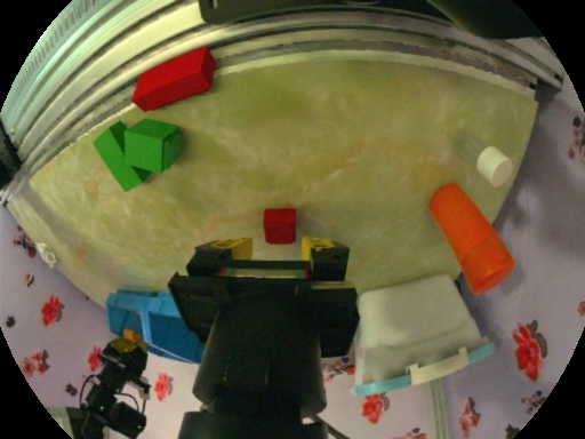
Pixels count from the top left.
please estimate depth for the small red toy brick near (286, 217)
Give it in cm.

around 21.1 cm

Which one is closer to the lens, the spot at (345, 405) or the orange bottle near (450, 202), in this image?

the orange bottle near (450, 202)

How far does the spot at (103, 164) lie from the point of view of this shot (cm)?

around 17.2 cm

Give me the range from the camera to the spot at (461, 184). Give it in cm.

around 19.5 cm

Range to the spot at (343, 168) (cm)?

around 18.9 cm

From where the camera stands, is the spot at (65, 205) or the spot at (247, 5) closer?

the spot at (247, 5)

